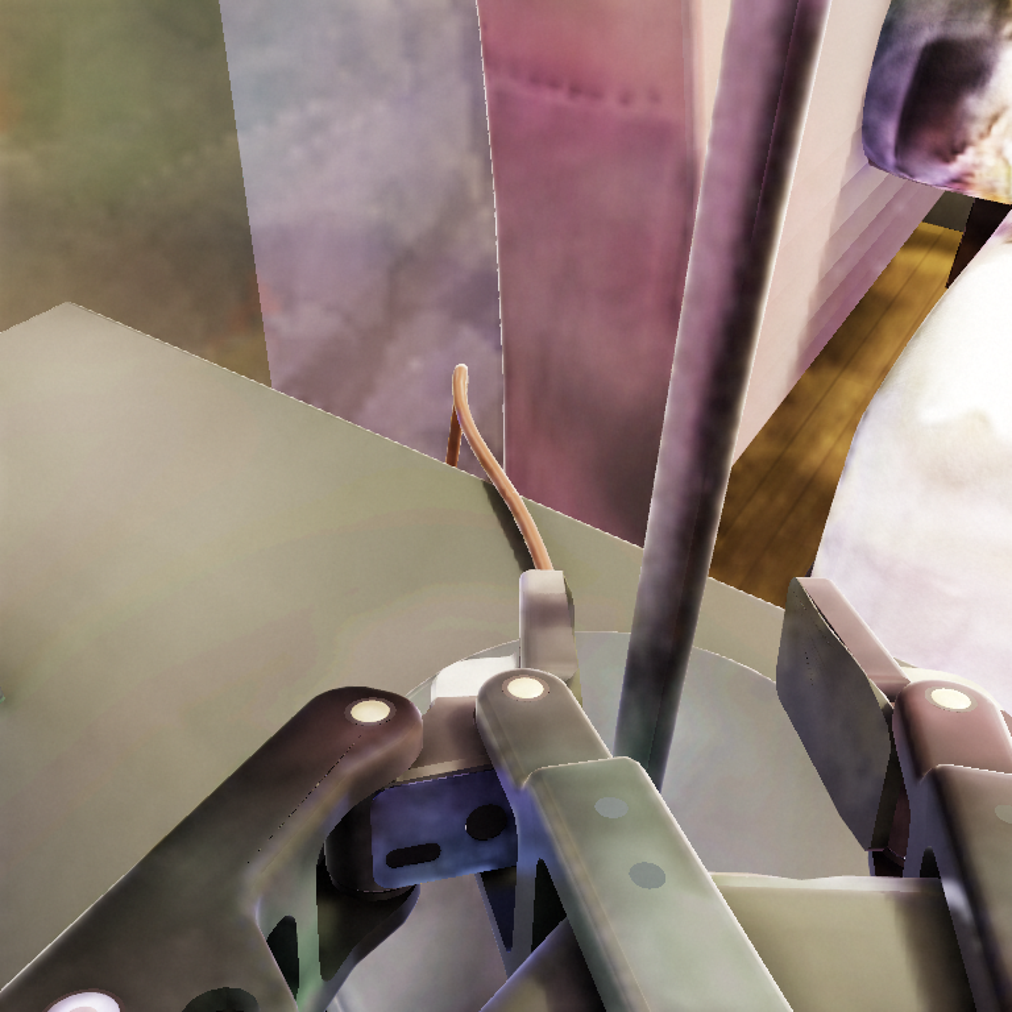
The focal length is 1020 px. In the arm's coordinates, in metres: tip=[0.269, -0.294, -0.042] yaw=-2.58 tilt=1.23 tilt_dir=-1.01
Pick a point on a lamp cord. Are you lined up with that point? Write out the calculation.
Lamp cord: pixel (538, 547)
Going straight down, the gripper lands at: (636, 803)
Gap right in the image ≈ -0.016 m
Gap up in the image ≈ 0.102 m
Image right, in the arm's axes = (cos(yaw), sin(yaw)) = (cos(-2.58), sin(-2.58)) = (-0.846, -0.533)
Image up, in the arm's axes = (-sin(yaw), cos(yaw)) = (0.533, -0.846)
Move = gap right · image right + gap up · image up = -0.016 · (-0.846, -0.533) + 0.102 · (0.533, -0.846) = (0.068, -0.078) m
Goal = tip + move = (0.269, -0.294) + (0.068, -0.078) = (0.337, -0.372) m
Length of the move = √(0.068² + (-0.078)²) = 0.103 m
Lined up (within 0.02 m)? 0.103 ≥ 0.02, so no
